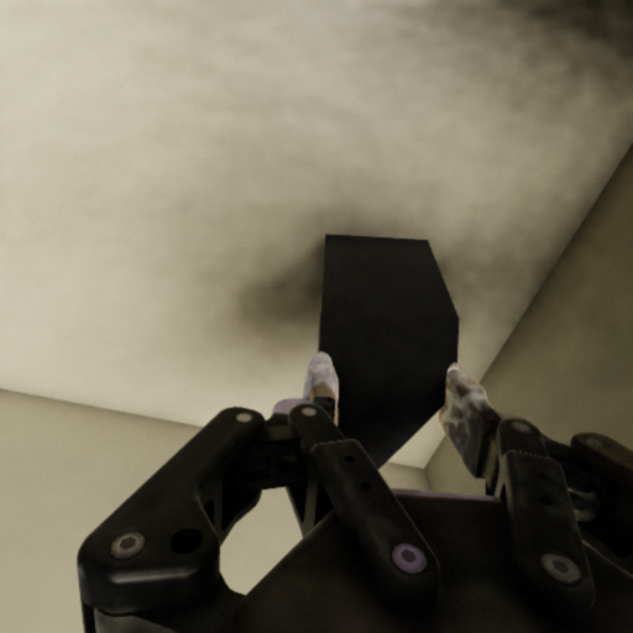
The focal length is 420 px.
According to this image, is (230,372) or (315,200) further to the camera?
(230,372)

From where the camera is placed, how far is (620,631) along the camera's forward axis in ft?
0.22

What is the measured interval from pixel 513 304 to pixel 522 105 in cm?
11.4

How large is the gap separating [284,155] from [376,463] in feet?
0.50

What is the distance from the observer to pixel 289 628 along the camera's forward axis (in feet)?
0.21

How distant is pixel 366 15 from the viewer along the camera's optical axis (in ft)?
0.60

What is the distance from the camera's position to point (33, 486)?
0.843 feet

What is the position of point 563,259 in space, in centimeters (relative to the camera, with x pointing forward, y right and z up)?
(23.9, 14.1, 3.3)

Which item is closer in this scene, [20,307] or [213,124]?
[213,124]

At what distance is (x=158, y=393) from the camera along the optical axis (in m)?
0.31

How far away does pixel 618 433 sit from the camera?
0.18 meters

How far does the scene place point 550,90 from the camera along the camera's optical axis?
196mm

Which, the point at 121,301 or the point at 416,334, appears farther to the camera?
the point at 121,301

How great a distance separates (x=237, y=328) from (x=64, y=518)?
15.0cm

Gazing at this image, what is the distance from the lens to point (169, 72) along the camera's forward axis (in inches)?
7.66

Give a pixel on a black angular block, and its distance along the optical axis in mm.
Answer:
[367,322], 174 mm

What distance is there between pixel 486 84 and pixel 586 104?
5.0 centimetres

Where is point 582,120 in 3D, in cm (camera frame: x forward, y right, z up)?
(20.3, 12.9, 9.5)
